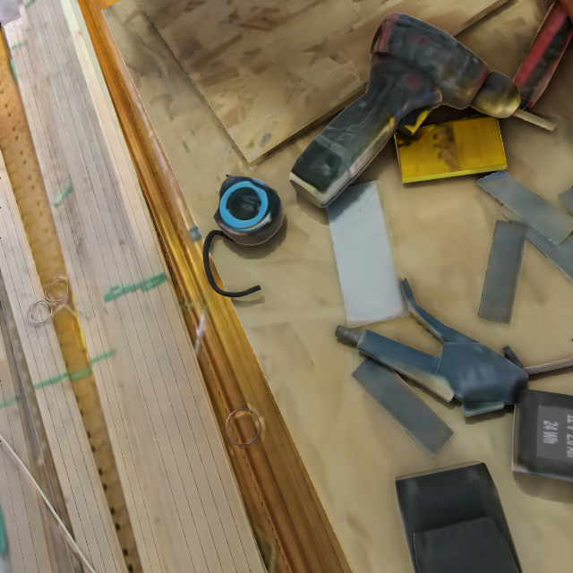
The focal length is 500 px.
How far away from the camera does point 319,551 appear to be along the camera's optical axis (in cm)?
109.2

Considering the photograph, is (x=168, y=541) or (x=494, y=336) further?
(x=168, y=541)

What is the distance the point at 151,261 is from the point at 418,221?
940 mm

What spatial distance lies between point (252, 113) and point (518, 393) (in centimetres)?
39.5

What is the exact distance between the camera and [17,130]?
5.321 feet

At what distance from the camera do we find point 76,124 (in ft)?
4.748

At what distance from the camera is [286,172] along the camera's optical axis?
54.3 cm

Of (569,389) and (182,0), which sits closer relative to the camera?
(569,389)

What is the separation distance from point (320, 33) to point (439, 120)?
172 mm

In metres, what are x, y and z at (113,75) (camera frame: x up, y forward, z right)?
(0.667, 1.577, -0.548)

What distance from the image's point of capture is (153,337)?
1.254 metres

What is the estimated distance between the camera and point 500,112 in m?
0.499

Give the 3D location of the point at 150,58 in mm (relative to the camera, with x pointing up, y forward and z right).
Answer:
(281, 614, -167)

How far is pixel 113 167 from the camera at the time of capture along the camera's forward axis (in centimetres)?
139.1

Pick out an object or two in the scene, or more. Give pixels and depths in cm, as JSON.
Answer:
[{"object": "grey metal strip", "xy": [508, 243], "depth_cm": 48.3}, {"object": "flat strip", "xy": [371, 229], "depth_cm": 50.9}, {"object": "long orange-brown strips", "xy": [158, 196], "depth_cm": 143.3}]

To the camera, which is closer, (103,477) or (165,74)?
(165,74)

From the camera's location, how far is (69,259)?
142.6 cm

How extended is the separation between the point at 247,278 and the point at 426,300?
181mm
